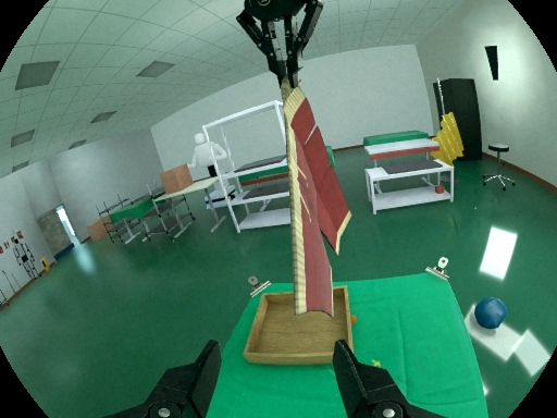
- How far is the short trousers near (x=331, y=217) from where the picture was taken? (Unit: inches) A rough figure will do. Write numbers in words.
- seventeen inches
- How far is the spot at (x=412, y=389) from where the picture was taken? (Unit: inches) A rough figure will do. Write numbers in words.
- nine inches
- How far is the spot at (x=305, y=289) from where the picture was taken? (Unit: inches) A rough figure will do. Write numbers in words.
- eight inches
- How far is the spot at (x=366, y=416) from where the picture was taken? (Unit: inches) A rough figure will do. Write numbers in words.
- two inches
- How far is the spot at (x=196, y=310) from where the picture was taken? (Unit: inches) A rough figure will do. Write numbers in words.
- sixty-one inches
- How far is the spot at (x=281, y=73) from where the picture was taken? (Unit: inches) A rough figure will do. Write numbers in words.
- ten inches
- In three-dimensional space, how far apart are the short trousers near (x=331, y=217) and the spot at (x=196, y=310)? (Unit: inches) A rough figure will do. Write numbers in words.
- sixty-three inches
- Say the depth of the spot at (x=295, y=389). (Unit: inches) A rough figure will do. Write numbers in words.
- thirteen inches
